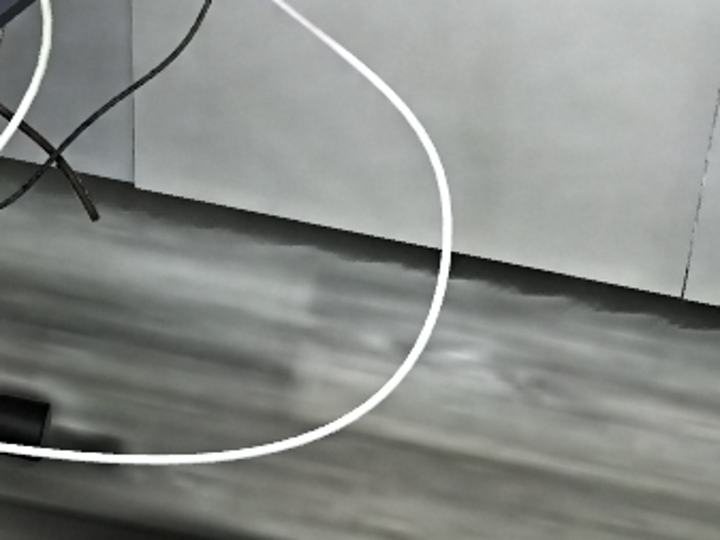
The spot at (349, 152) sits four hundred thirty-three centimetres from the camera.
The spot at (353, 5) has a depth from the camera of four hundred twelve centimetres.
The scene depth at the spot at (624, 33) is four hundred eight centimetres.
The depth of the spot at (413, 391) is four hundred fifty-two centimetres.
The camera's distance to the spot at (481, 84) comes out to four hundred nineteen centimetres.
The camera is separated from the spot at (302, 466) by four hundred forty-eight centimetres.
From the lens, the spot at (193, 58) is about four hundred twenty-five centimetres away.
